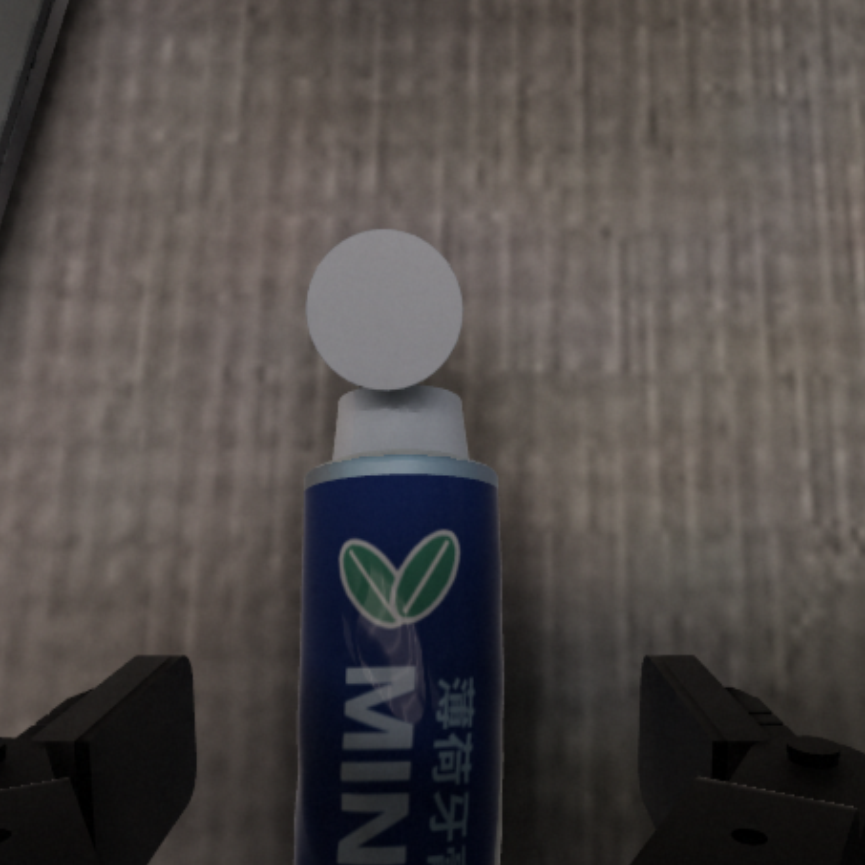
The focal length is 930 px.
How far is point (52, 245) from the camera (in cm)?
21.0
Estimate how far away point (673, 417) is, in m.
0.202
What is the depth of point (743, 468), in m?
0.200
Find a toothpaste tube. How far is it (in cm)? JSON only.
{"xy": [400, 715], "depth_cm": 15.2}
